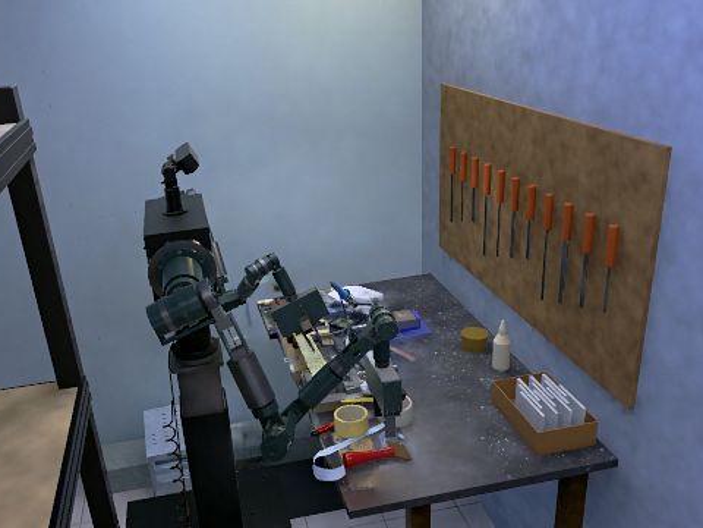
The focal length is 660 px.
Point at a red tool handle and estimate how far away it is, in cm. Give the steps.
Position in the image: (349, 456)
Edge pixels: (342, 460), (395, 453)
Size in the image = √((395 - 342)² + (460 - 453)²) = 53 px
Actual size ≈ 13.5 cm
Distance from the camera = focal length · actual size / size in the image = 660 · 13.5 / 53 = 168.1 cm
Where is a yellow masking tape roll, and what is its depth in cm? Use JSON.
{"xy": [353, 430], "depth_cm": 172.3}
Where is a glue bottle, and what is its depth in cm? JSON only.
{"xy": [504, 341], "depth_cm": 194.7}
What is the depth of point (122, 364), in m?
2.818
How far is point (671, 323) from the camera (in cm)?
140.5
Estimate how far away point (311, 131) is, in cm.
259.9
